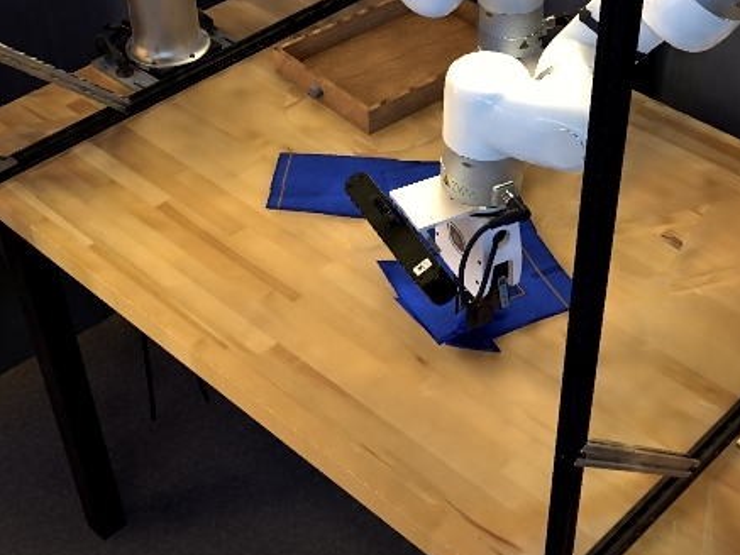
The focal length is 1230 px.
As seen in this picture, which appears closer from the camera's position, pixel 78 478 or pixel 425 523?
pixel 425 523

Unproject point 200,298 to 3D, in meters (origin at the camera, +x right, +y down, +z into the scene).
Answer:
(-0.196, 0.025, 1.437)

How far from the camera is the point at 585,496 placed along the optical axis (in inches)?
47.23

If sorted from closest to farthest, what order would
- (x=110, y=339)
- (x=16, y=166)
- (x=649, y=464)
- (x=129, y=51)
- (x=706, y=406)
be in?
(x=649, y=464), (x=706, y=406), (x=16, y=166), (x=129, y=51), (x=110, y=339)

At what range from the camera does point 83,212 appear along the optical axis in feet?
5.138

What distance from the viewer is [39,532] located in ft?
7.172

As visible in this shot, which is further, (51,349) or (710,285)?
(51,349)

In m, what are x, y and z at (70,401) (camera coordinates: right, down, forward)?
(-0.467, 0.194, 1.938)

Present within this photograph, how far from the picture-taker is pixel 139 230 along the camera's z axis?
60.41 inches

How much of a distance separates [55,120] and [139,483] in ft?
2.625

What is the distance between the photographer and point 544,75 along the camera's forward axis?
3.584ft

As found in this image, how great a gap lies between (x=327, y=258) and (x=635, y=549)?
0.531 m

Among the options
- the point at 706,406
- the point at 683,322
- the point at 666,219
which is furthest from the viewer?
the point at 666,219

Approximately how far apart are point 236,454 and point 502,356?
1060 millimetres

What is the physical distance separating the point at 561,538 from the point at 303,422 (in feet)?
1.211

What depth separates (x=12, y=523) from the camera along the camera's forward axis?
7.225 ft

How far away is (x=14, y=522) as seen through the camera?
7.234 ft

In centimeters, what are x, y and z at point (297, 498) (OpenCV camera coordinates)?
(-13.1, 39.8, 221.9)

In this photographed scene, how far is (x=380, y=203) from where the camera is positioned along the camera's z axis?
112.9cm

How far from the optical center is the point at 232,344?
1378 millimetres

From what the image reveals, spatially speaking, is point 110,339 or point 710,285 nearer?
point 710,285

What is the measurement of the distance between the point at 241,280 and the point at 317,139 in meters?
0.295

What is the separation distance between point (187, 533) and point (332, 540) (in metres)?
0.257
